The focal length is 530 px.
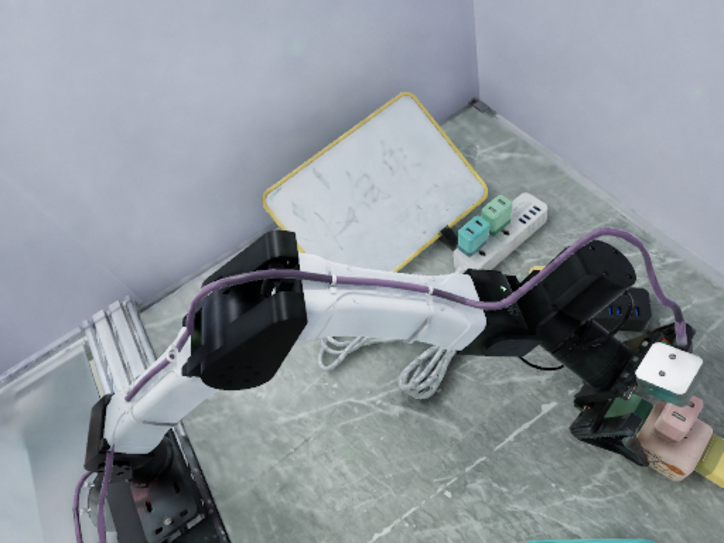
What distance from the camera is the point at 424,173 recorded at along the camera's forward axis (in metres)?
0.815

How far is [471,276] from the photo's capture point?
516mm

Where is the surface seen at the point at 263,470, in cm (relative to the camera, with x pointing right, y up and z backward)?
(-12.9, -26.1, -69.2)

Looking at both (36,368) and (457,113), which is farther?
(457,113)

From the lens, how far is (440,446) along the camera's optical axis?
661 millimetres

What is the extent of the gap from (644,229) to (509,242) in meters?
0.196

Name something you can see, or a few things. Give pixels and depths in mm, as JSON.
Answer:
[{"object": "white power strip", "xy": [529, 215], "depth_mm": 783}, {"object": "teal plug", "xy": [478, 235], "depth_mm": 729}, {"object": "pink plug", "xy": [672, 416], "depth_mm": 527}, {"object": "whiteboard", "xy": [362, 224], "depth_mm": 788}, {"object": "green plug", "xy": [502, 208], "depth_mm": 743}]

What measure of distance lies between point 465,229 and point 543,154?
0.836 ft

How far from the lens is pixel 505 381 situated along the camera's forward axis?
68.8cm

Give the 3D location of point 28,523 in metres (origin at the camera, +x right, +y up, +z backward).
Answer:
(-0.454, -0.344, -0.717)

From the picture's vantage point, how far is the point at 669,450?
55.3 cm

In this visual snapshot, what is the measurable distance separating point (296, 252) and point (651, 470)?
1.577 ft

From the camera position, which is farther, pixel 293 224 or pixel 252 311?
pixel 293 224

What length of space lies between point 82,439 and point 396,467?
0.466 meters

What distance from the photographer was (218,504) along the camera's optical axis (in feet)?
2.234

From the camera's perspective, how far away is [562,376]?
67.6cm

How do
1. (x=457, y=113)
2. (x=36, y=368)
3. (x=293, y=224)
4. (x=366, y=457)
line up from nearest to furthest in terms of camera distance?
1. (x=366, y=457)
2. (x=293, y=224)
3. (x=36, y=368)
4. (x=457, y=113)

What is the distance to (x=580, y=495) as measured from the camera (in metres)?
0.599
